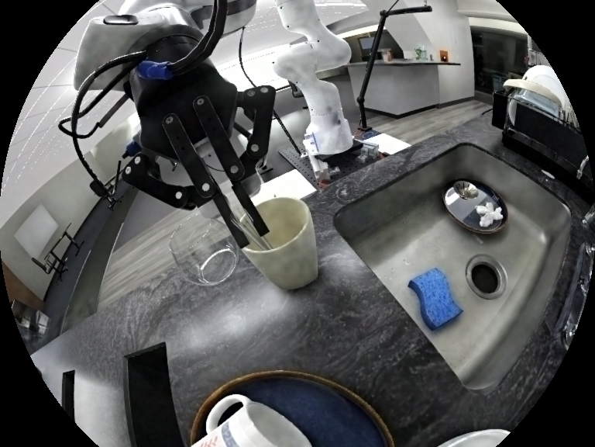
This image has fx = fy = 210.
**So which is further, the spot at column 165, row 45 or the blue sponge at column 437, row 295?**
blue sponge at column 437, row 295

**Find the real distance, not the image one, between the clear straw at column 237, row 213 and the blue sponge at column 437, row 295. Measure in mm. Digits only.**
392

**Which is farther from the spot the photo was taken from, the clear straw at column 237, row 213 or the clear glass container at column 211, row 242?**
clear glass container

